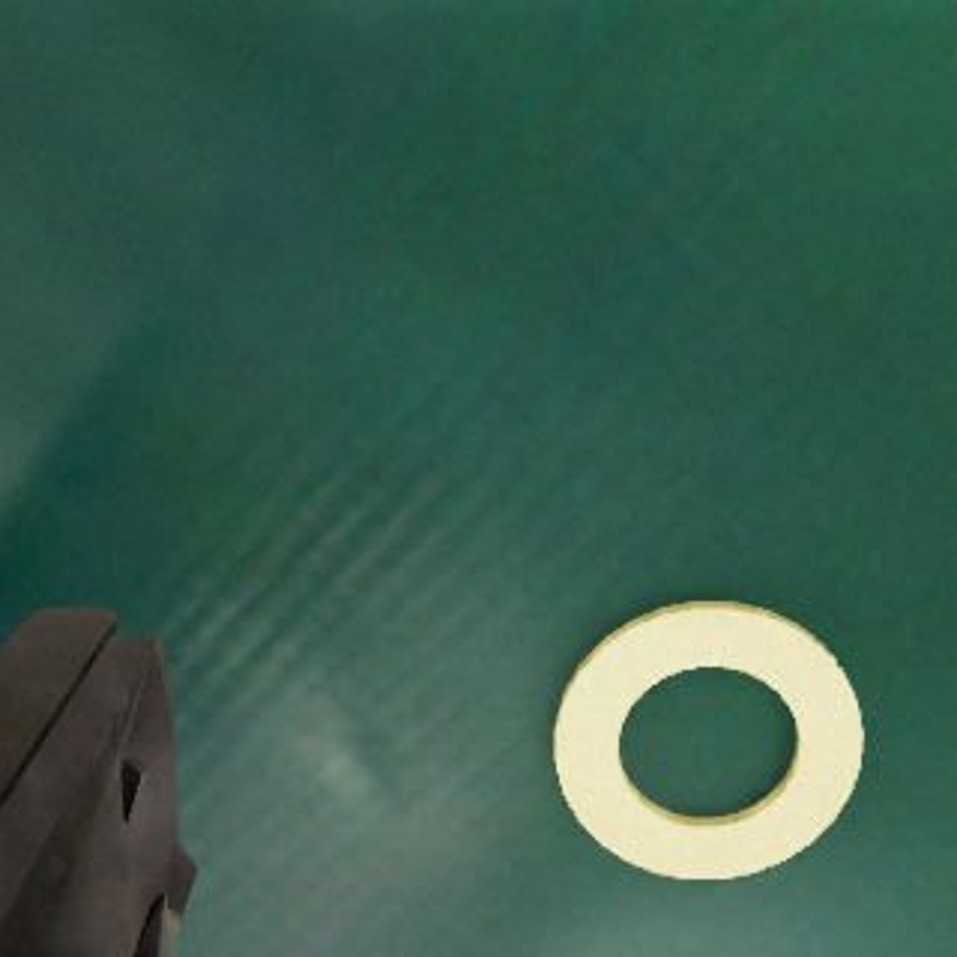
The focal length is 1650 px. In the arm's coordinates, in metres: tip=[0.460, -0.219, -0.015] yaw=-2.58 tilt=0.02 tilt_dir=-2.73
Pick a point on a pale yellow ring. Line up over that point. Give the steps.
Pale yellow ring: pixel (680, 647)
Where the gripper would land: (614, 433)
Error right in the image ≈ 0.004 m
Error up in the image ≈ -0.016 m
Image right, in the arm's axes = (cos(yaw), sin(yaw)) = (cos(-2.58), sin(-2.58)) = (-0.846, -0.533)
Image up, in the arm's axes = (-sin(yaw), cos(yaw)) = (0.533, -0.846)
Move = error right · image right + error up · image up = 0.004 · (-0.846, -0.533) + (-0.016) · (0.533, -0.846) = (-0.012, 0.011) m
Goal = tip + move = (0.460, -0.219) + (-0.012, 0.011) = (0.448, -0.208) m
Length of the move = √((-0.012)² + 0.011²) = 0.016 m
Lined up to begin with (within 0.02 m)? 0.016 < 0.02, so yes
